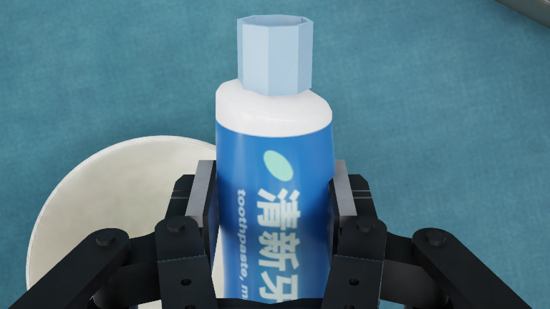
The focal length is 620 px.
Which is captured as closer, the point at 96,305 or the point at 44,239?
the point at 96,305

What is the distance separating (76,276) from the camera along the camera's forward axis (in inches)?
5.97

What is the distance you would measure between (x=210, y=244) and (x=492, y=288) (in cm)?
8.1

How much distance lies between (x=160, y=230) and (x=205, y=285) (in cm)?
3.3

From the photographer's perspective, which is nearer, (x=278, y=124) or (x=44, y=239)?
(x=278, y=124)

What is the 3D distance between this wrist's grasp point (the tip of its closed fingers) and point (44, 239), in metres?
0.121

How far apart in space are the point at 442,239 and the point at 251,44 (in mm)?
76

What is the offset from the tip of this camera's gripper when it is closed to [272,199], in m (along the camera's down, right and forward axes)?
(0.001, 0.000, -0.020)

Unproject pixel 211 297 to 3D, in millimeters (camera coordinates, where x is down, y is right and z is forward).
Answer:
(32, -14, 138)

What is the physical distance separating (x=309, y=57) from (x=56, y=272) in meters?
0.093

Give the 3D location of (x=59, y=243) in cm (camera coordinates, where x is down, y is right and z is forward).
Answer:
(4.1, -9.9, 28.4)

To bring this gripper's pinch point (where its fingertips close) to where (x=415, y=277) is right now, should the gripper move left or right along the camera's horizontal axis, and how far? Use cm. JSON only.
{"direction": "right", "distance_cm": 3.9}

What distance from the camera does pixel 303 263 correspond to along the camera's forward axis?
0.202 metres

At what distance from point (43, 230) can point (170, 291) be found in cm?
15.1

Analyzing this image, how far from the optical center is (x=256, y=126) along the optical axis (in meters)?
0.180

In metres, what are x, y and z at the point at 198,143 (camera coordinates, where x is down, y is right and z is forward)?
(-0.005, -0.033, 0.262)

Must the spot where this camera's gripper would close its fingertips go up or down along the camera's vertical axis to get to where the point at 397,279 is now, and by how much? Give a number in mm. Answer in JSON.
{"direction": "down", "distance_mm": 21}

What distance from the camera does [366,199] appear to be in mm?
193

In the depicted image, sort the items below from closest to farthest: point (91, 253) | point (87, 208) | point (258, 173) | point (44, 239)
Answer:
point (91, 253), point (258, 173), point (44, 239), point (87, 208)

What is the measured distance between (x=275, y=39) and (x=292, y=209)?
53 mm

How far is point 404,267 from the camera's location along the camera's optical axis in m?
0.165

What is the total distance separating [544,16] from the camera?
0.302m

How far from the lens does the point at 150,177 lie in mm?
307

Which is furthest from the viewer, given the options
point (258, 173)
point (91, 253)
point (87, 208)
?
point (87, 208)

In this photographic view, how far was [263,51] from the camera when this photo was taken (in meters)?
0.177

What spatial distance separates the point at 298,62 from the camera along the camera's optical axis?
0.180 metres

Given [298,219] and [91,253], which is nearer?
[91,253]
